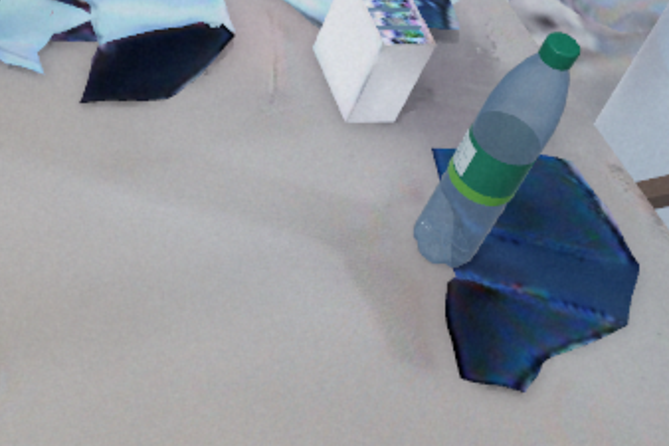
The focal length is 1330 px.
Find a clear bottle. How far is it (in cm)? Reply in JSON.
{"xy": [479, 197], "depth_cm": 121.9}
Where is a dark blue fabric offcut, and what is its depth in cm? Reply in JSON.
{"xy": [519, 294], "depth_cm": 129.8}
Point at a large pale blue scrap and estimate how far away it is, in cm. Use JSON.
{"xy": [155, 10], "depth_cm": 144.7}
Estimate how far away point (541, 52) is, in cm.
112.8
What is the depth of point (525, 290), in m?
1.305
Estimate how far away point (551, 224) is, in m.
1.375
